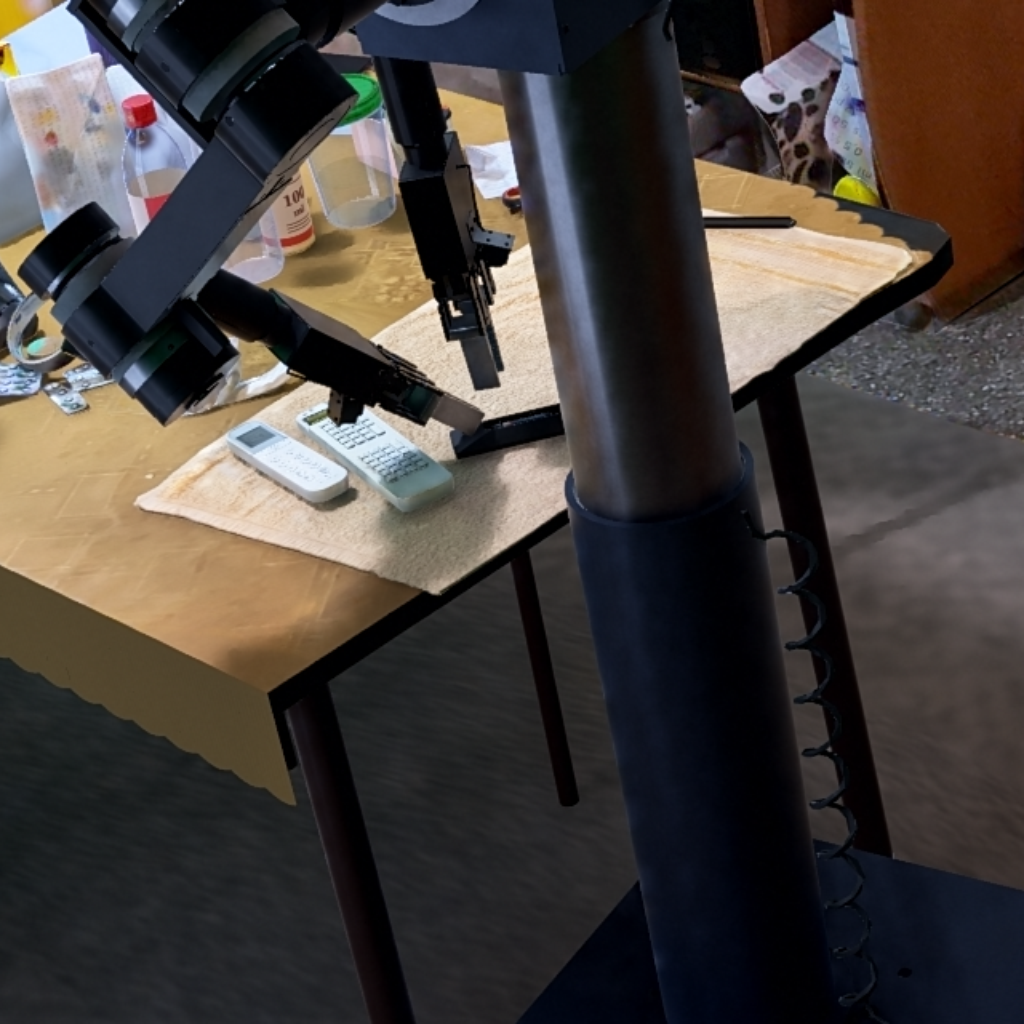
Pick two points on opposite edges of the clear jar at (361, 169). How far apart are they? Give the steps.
Actual span ≈ 7.8 cm
Edge pixels: (313, 177), (390, 165)
Span in the image = √((390 − 313)² + (177 − 165)²) = 78 px
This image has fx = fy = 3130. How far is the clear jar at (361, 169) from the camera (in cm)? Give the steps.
Depth = focal length × actual span / span in the image = 3130 × 7.8 / 78 = 313.0 cm
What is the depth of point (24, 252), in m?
3.248
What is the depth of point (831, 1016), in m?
2.803
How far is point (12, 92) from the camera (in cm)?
308.6
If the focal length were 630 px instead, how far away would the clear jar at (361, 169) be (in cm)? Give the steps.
Depth = focal length × actual span / span in the image = 630 × 7.8 / 78 = 63.0 cm
